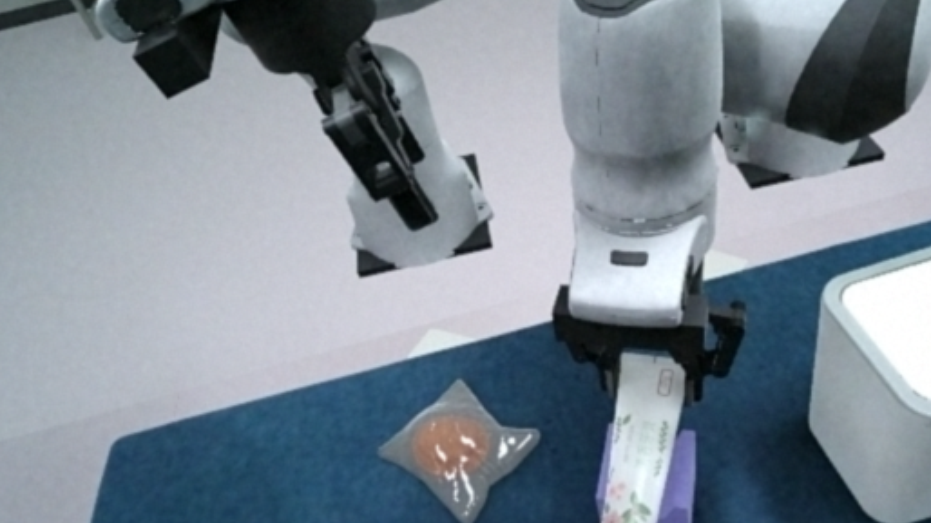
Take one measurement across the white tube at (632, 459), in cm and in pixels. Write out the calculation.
True size ≈ 4.4 cm
Opposite edges: (610, 457), (670, 464)
Apparent size = √((670 − 610)² + (464 − 457)²) = 60 px
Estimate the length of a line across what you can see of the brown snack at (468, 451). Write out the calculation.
True size ≈ 10.1 cm
Opposite edges: (421, 412), (499, 477)
Apparent size = √((499 − 421)² + (477 − 412)²) = 102 px
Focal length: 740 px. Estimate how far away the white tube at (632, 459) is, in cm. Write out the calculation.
Depth = focal length × true size / apparent size = 740 × 4.4 / 60 = 54.3 cm
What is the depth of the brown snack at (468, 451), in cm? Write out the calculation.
Depth = focal length × true size / apparent size = 740 × 10.1 / 102 = 73.3 cm
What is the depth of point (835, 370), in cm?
56.6
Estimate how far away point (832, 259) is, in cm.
81.2
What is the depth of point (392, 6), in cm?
70.9
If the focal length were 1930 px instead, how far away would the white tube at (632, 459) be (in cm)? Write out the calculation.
Depth = focal length × true size / apparent size = 1930 × 4.4 / 60 = 141.5 cm
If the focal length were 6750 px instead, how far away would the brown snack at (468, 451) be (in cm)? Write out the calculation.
Depth = focal length × true size / apparent size = 6750 × 10.1 / 102 = 668.4 cm
